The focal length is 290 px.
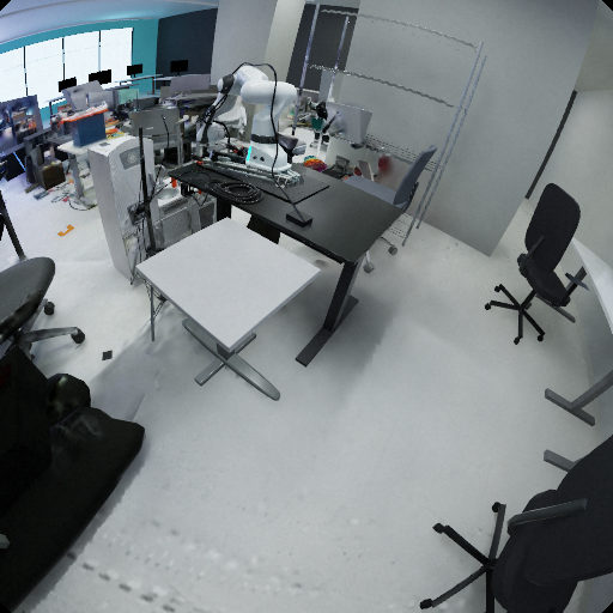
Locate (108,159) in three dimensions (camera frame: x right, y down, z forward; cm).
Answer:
(-90.0, -66.6, 100.3)

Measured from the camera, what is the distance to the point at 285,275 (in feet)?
2.986

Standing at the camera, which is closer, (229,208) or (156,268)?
(156,268)

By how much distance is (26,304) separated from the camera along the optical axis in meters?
0.792

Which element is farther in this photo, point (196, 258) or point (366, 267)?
point (366, 267)

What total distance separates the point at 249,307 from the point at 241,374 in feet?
2.020

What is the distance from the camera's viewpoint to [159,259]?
2.853 ft

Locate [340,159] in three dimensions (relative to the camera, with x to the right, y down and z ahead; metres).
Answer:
(0.354, -1.521, 2.772)

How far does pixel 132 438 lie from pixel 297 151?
1.435 meters

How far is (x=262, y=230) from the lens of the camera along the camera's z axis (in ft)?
5.178

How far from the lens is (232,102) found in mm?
1289

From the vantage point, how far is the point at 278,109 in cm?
105.0

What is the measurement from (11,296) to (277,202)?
1.235m

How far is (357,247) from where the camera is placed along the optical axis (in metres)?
0.999

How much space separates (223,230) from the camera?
102.5 centimetres

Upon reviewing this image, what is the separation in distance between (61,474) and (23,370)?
1.362 ft

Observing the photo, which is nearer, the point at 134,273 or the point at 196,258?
the point at 196,258
